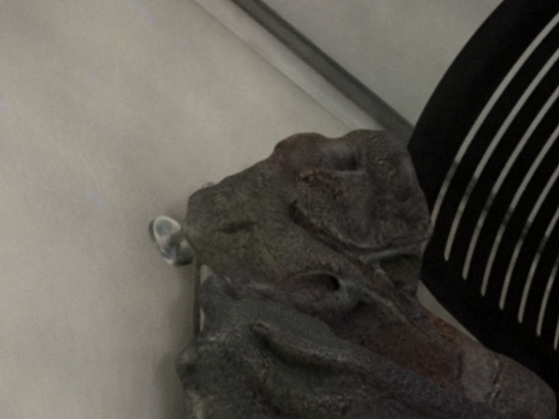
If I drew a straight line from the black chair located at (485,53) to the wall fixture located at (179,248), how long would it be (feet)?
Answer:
1.5 feet.
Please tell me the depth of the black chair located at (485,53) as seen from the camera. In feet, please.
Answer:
6.9 feet.
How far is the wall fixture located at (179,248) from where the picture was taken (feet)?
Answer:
6.1 feet.
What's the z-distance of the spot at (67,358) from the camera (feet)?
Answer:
5.4 feet.
